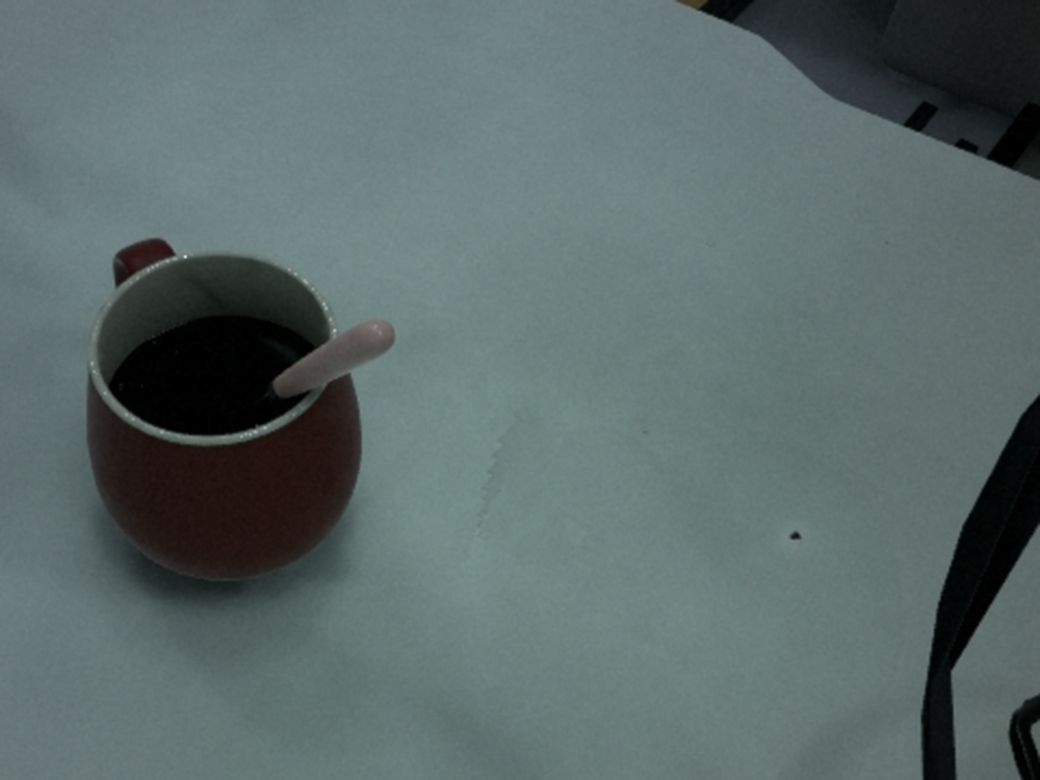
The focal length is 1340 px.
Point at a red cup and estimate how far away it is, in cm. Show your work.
Pixel: (178, 360)
Edges: (224, 249), (224, 580)
Size in the image = 580 - 249 = 331 px
Real size: about 10.7 cm
Depth = focal length * real size / size in the image = 1340 * 10.7 / 331 = 43.3 cm
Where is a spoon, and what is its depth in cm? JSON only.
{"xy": [349, 356], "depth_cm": 36.9}
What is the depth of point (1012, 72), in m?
1.116
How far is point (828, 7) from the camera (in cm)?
122.5
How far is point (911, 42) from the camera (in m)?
1.147
